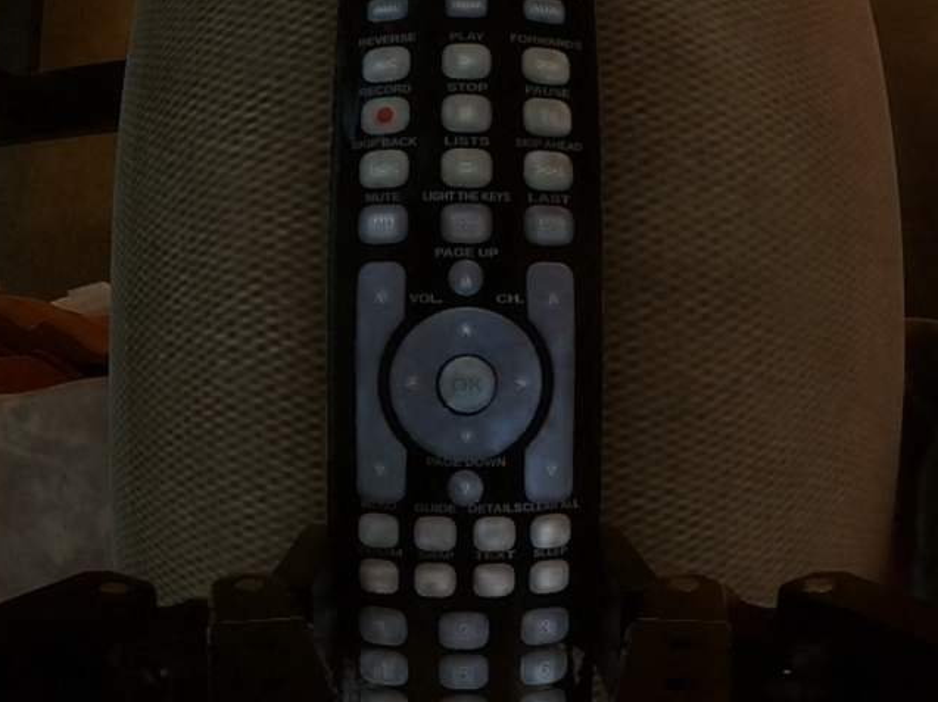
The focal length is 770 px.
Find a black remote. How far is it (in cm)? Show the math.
Position in the image: (480, 592)
Opposite edges: (327, 289), (603, 289)
Apparent span = 603 - 327 = 276 px
Physical span ~ 4.8 cm
Distance = focal length * physical span / apparent span = 770 * 4.8 / 276 = 13.4 cm
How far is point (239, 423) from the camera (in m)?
0.17
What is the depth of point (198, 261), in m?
0.18
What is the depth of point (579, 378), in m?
0.13
